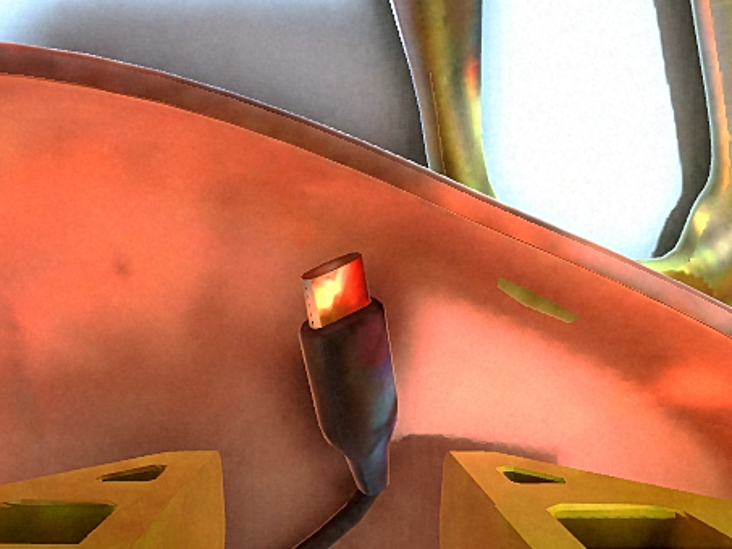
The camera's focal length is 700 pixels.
(1) For this image, determine the depth of the cable @ (367, 417).
A) 2.0 inches
B) 1.2 inches
C) 3.4 inches
Solution: C
(2) Can you tell how far the surface at (650, 440) is from the camera?
A) 2.6 inches
B) 3.7 inches
Solution: B
(3) How far does the surface at (558, 431) lie from the point of view of this shot?
A) 3.8 inches
B) 2.0 inches
Solution: A
(4) Estimate the distance between the camera and the surface at (361, 481).
A) 7.8 inches
B) 3.6 inches
C) 0.8 inches
D) 1.6 inches
Solution: B
(5) Using depth, how far is the surface at (361, 481) from the cable @ (367, 417)?
Solution: 0.5 inches
(6) How far back from the lens is the surface at (197, 246)?
A) 1.7 inches
B) 3.3 inches
Solution: B
(7) Estimate the camera's range to the surface at (4, 318).
A) 1.7 inches
B) 0.9 inches
C) 6.8 inches
D) 3.4 inches
Solution: D
